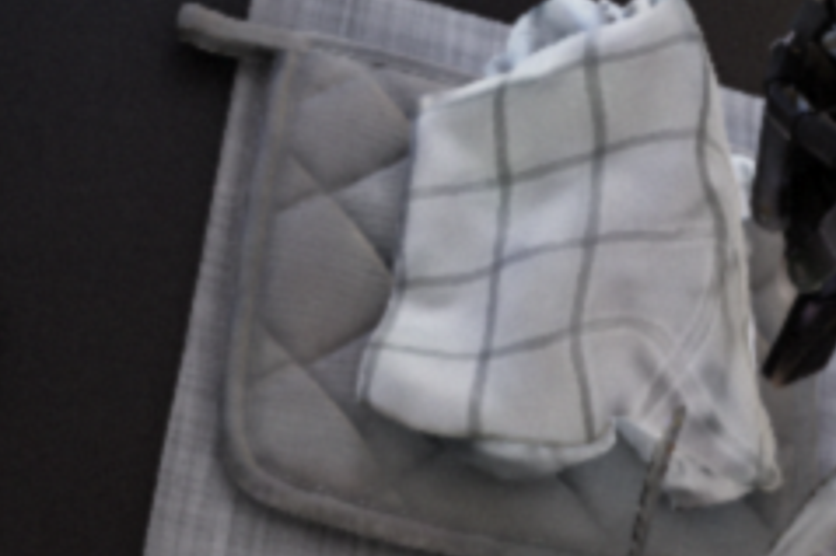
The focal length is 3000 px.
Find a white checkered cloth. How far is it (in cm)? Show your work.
Location: (599, 166)
Edge pixels: (395, 276), (744, 236)
Span in pixels = √((744 − 395)² + (276 − 236)²) = 351 px
Real span ≈ 12.4 cm
Depth = focal length × real span / span in pixels = 3000 × 12.4 / 351 = 106.0 cm
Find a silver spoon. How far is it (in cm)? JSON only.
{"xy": [659, 466], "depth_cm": 86.9}
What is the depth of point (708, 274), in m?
1.009
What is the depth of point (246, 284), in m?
1.031
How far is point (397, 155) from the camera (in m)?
1.086
